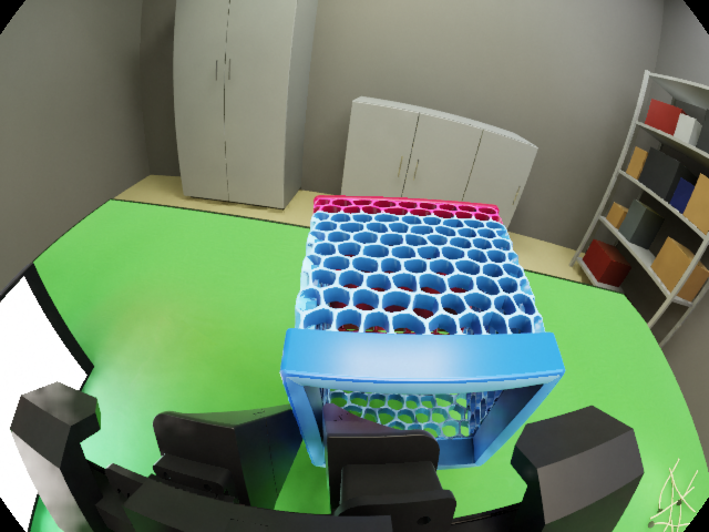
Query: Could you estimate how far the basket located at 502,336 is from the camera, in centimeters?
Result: The camera is 9.0cm from the basket located at 502,336.
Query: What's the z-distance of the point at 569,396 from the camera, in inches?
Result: 11.2in, roughly.
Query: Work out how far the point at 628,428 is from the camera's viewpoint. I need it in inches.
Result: The camera is 1.6in from the point at 628,428.
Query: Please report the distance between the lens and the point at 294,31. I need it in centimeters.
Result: 129.6cm from the camera.
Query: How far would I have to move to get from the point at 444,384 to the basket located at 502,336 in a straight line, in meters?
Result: Just about 0.029m.
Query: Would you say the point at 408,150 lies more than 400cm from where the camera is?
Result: No.
